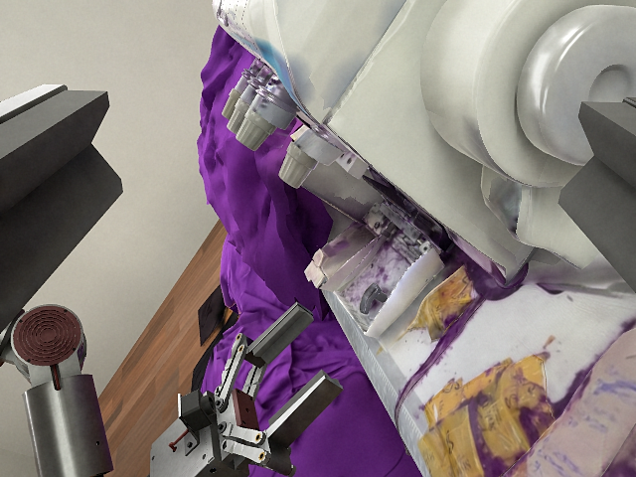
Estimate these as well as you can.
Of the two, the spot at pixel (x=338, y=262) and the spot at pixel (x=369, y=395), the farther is the spot at pixel (x=369, y=395).
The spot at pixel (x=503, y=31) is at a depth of 0.234 meters.
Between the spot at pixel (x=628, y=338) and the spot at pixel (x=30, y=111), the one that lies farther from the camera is the spot at pixel (x=628, y=338).
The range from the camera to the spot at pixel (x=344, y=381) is 1.265 meters.
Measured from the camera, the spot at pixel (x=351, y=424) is 1.263 meters away.
